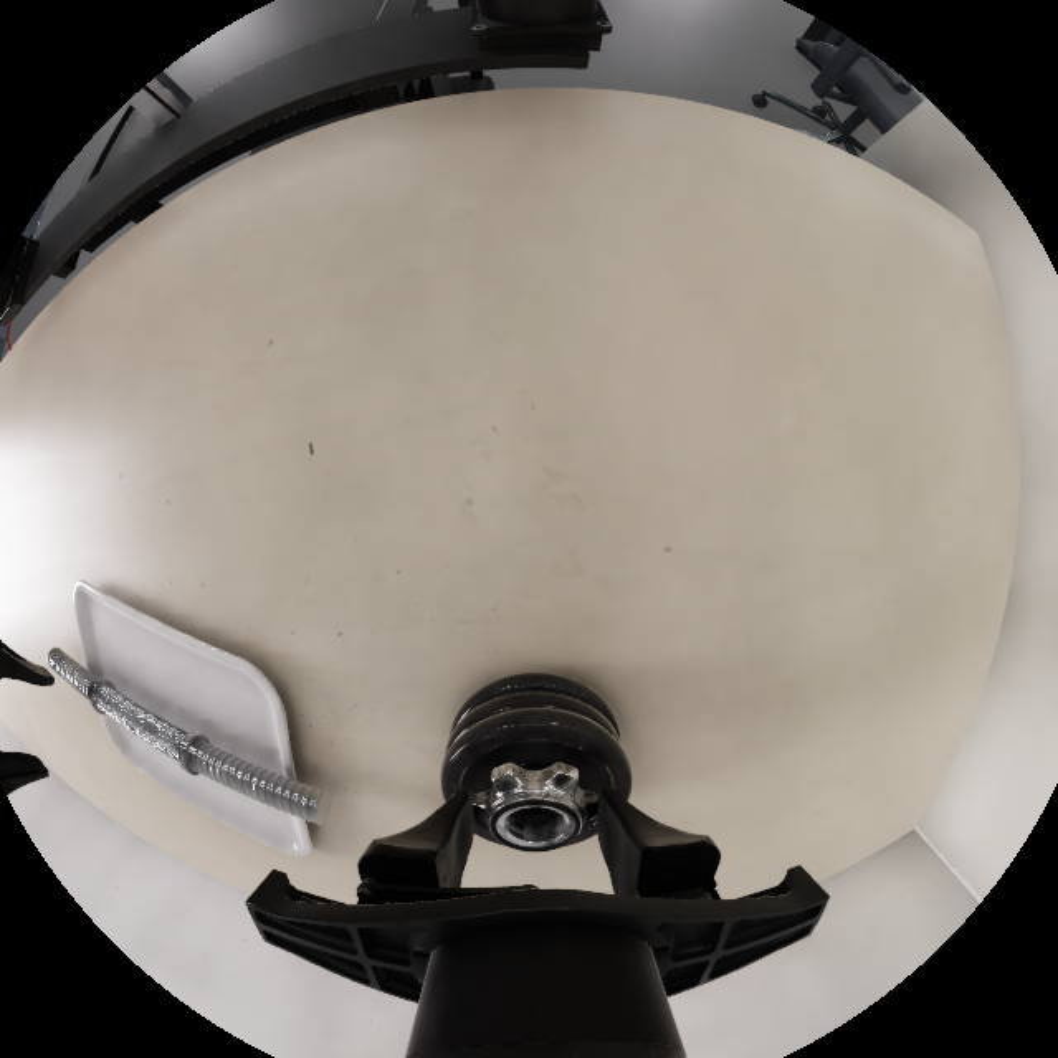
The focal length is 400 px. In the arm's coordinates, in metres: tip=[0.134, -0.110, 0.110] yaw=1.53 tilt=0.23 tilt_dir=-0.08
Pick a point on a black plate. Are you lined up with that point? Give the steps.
Black plate: at (595, 701)
Spot straight below the gripper: (534, 735)
Error right in the image ≈ 0.030 m
Error up in the image ≈ 0.031 m
Image right, in the arm's axes = (cos(yaw), sin(yaw)) = (cos(1.53), sin(1.53)) = (0.041, 0.999)
Image up, in the arm's axes = (-sin(yaw), cos(yaw)) = (-0.999, 0.041)
Move = error right · image right + error up · image up = 0.030 · (0.041, 0.999) + 0.031 · (-0.999, 0.041) = (-0.030, 0.031) m
Goal = tip + move = (0.134, -0.110) + (-0.030, 0.031) = (0.104, -0.079) m
Length of the move = √((-0.030)² + 0.031²) = 0.043 m
Lined up (within 0.02 m)? 0.043 ≥ 0.02, so no
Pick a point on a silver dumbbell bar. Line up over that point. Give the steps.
Silver dumbbell bar: at (308, 799)
Spot straight below the gripper: (534, 735)
Error right in the image ≈ -0.137 m
Error up in the image ≈ -0.045 m
Image right, in the arm's axes = (cos(yaw), sin(yaw)) = (cos(1.53), sin(1.53)) = (0.041, 0.999)
Image up, in the arm's axes = (-sin(yaw), cos(yaw)) = (-0.999, 0.041)
Move = error right · image right + error up · image up = -0.137 · (0.041, 0.999) + (-0.045) · (-0.999, 0.041) = (0.039, -0.139) m
Goal = tip + move = (0.134, -0.110) + (0.039, -0.139) = (0.173, -0.249) m
Length of the move = √(0.039² + (-0.139)²) = 0.144 m
Lined up before the move (within 0.02 m)? 0.144 ≥ 0.02, so no
